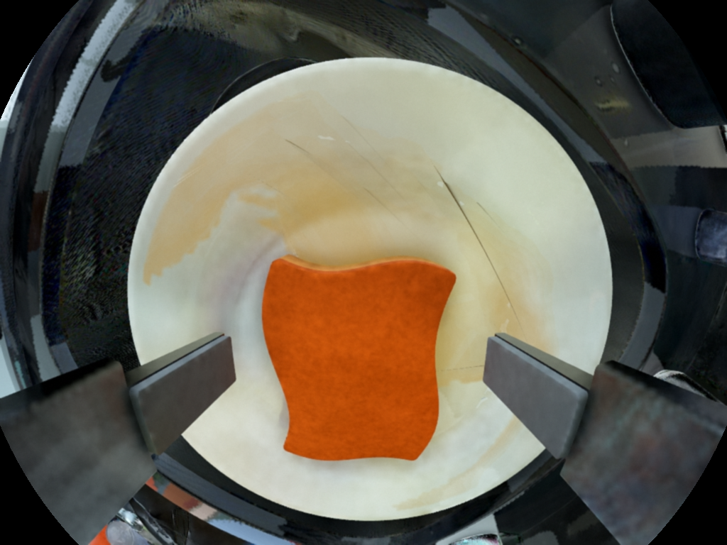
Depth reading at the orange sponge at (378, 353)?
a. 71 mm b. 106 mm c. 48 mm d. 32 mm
b
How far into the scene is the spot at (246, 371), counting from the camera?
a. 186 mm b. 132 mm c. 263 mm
b
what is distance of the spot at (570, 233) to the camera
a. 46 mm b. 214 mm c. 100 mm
c
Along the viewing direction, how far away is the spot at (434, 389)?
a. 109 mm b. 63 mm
a
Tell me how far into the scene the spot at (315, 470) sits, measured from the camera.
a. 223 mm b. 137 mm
b
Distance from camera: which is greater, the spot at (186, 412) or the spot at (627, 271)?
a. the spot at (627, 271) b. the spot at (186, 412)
a
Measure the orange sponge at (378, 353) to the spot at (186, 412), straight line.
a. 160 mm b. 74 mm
b
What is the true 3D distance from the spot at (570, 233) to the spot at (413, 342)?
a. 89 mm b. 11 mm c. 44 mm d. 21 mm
a
